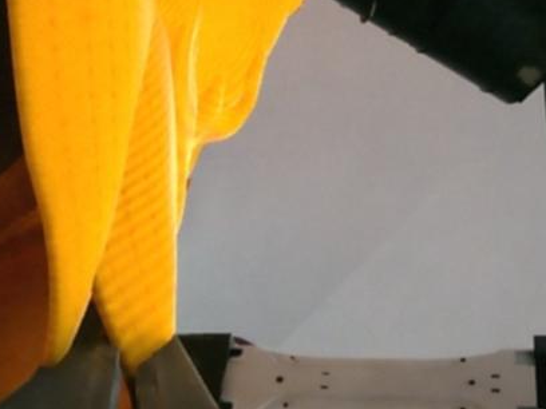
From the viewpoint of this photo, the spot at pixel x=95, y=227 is 114 mm away.
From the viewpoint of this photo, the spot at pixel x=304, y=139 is 917 mm away.
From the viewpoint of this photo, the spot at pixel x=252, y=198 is 947 mm away.
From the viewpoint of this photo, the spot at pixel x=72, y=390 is 102 mm away.
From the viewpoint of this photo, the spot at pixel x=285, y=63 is 888 mm away.
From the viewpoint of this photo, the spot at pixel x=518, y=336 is 986 mm away.
